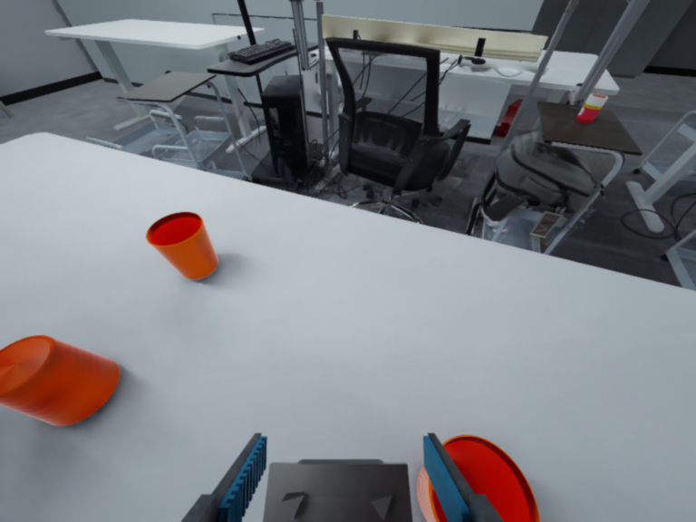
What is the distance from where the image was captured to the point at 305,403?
27.4 cm

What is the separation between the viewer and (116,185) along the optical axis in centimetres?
54.4

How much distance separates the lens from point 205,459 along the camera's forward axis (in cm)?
24.3

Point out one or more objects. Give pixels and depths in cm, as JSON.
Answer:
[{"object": "computer", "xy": [290, 126], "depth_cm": 151.0}, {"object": "keyboard", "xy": [278, 46], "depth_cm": 129.9}, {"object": "orange cup", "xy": [176, 239], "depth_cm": 37.8}, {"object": "chair", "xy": [401, 101], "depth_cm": 95.7}, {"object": "grey backpack", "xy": [546, 184], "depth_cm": 89.9}, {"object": "trolley", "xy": [164, 87], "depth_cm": 119.5}]

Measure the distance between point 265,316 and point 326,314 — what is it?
80mm

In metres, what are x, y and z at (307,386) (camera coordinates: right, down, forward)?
(-0.044, 0.138, 0.285)

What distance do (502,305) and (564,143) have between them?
0.812 m

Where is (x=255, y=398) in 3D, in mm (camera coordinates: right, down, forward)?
(-100, 147, 277)

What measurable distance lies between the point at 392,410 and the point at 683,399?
0.313 m

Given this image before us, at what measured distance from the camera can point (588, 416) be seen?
26.6cm

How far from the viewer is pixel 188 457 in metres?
0.244

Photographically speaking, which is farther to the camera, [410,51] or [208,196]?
[410,51]

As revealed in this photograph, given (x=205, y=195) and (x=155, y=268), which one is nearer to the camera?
(x=155, y=268)

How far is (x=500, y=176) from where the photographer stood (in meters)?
1.026

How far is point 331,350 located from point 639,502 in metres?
0.303

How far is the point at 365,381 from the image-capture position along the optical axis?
28.8cm

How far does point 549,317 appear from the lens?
0.341m

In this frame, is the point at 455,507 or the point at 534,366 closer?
the point at 455,507
